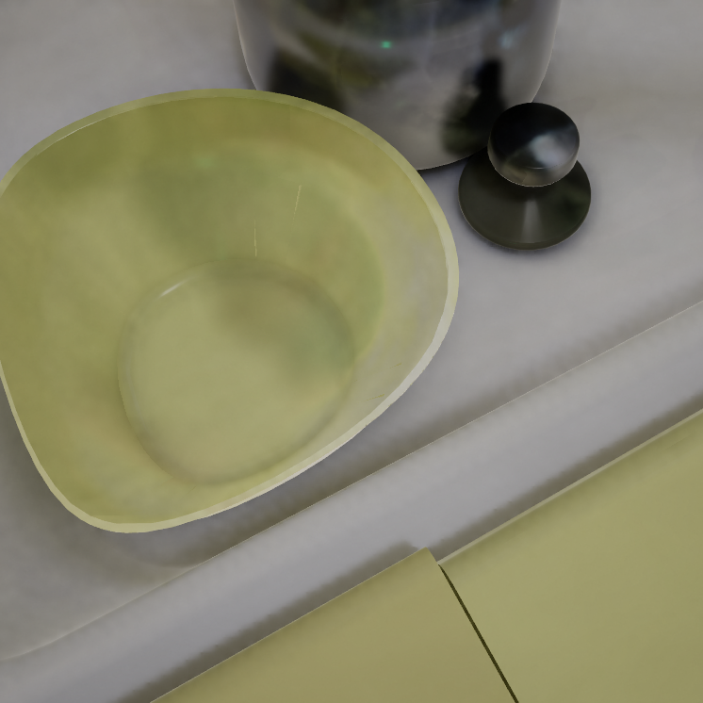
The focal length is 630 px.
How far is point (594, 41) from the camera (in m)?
0.391
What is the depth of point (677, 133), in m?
0.365
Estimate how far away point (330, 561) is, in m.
0.136
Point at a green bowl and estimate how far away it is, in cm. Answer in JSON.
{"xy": [112, 265], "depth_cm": 31.6}
